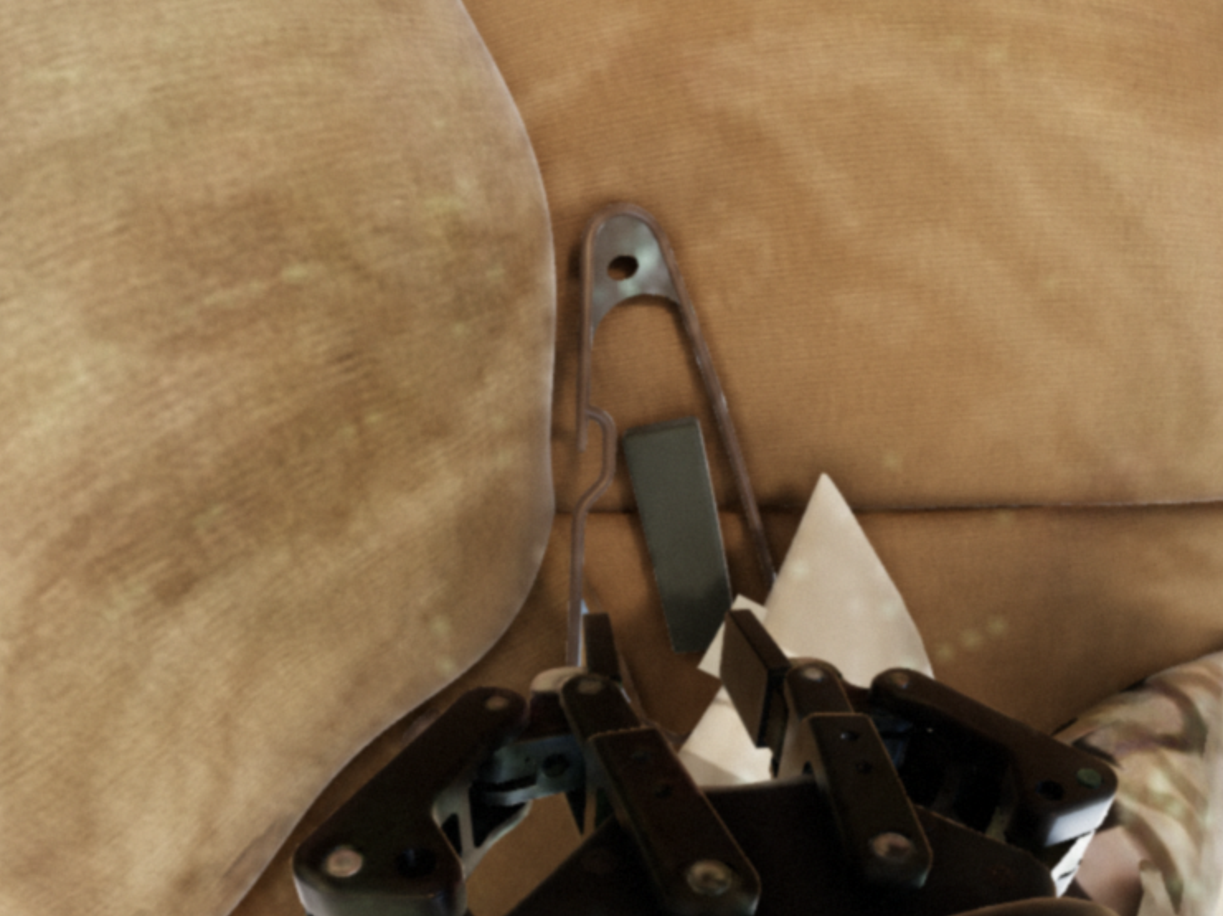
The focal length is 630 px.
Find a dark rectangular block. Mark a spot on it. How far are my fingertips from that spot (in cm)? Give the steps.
Where the fingertips would meet: at (665, 644), depth ≈ 16.7 cm
Dark rectangular block: at (670, 462), depth ≈ 32.9 cm
Forward = object depth - fingertip depth = 32.9 - 16.7 = 16.2 cm
Right of the fingertips ≈ 3.2 cm
Down from the fingertips ≈ -6.0 cm
Total distance = √(forward² + right² + down²) = √(16.2² + 3.2² + (-6.0)²) = 17.6 cm
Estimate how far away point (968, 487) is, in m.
0.307
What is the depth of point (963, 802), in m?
0.097
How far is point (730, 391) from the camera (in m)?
0.321
